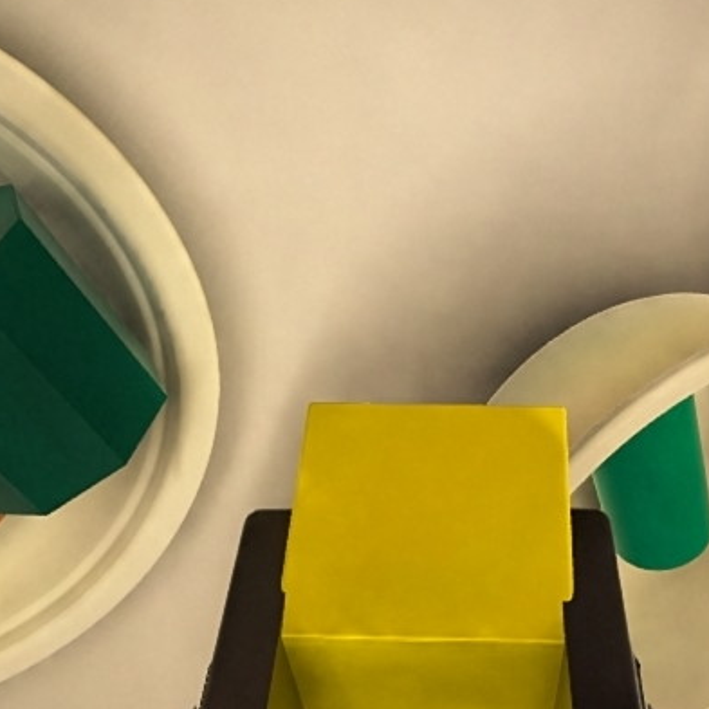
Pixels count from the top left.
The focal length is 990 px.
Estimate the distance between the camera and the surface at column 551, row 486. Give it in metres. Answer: 0.105
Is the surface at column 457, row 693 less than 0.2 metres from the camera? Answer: Yes
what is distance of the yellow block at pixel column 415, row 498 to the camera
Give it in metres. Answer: 0.106
